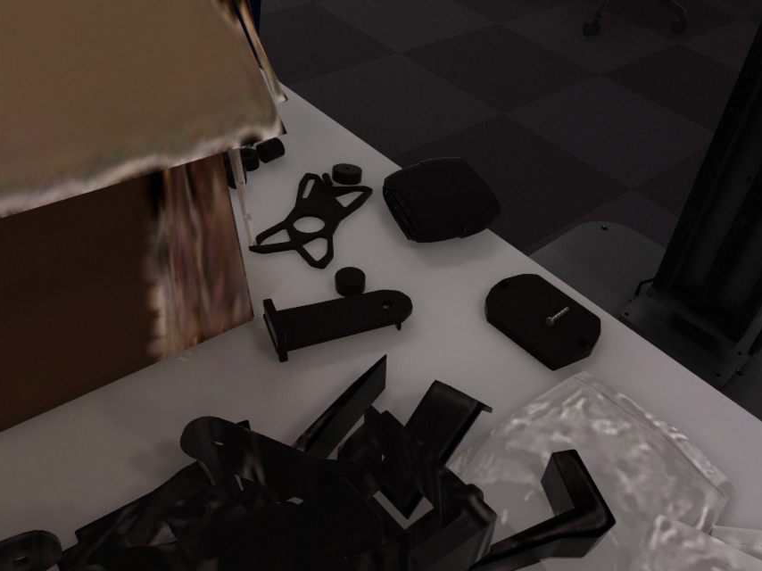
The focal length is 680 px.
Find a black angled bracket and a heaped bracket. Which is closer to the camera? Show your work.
Black angled bracket: pixel (295, 336), depth ≈ 39.8 cm
Heaped bracket: pixel (476, 528), depth ≈ 26.3 cm
Depths: 26.3 < 39.8
Closer: heaped bracket
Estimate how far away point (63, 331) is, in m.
0.336
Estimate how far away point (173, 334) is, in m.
0.384
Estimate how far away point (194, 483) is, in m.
0.328
